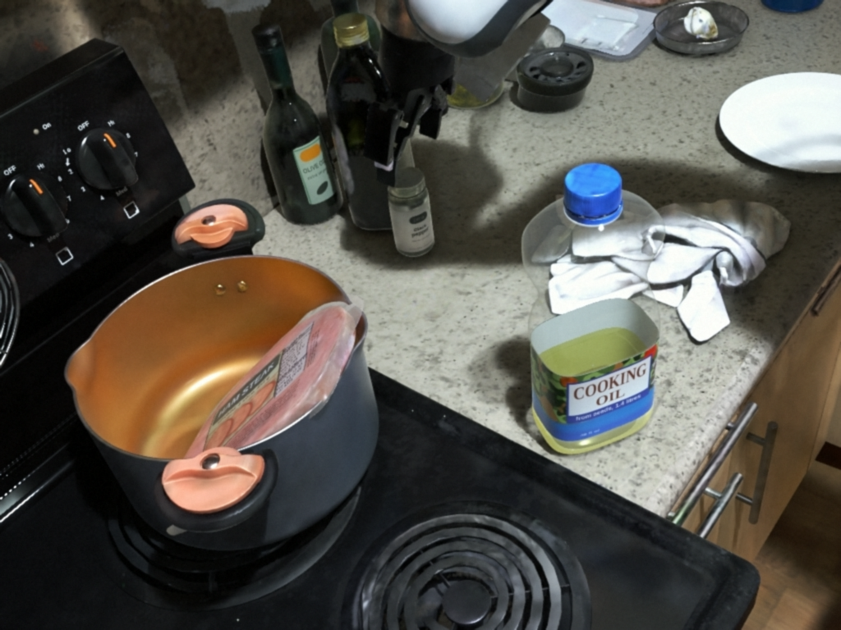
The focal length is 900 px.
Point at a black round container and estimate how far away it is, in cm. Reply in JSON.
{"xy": [554, 89], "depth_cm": 117.3}
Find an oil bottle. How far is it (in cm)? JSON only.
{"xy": [577, 259], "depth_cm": 64.7}
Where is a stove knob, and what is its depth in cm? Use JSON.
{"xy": [104, 149], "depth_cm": 74.7}
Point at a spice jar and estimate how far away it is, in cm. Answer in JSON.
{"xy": [415, 233], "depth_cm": 101.3}
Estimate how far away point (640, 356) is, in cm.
74.0
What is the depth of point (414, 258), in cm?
104.3
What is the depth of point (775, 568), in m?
1.641
